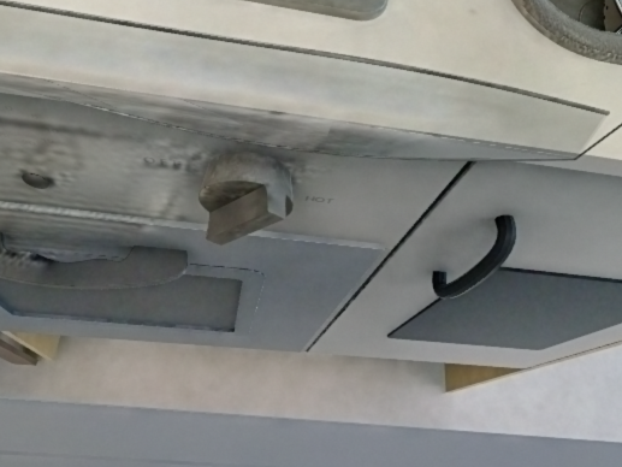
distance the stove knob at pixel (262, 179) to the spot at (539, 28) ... 12.6 centimetres
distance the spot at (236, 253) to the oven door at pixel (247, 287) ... 6.1 centimetres
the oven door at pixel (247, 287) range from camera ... 36.0 centimetres
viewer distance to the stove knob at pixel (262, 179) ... 20.5 centimetres
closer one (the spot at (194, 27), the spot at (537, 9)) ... The spot at (194, 27)
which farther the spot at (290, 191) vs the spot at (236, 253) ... The spot at (236, 253)
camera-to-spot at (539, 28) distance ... 20.8 centimetres
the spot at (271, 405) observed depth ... 78.6 centimetres
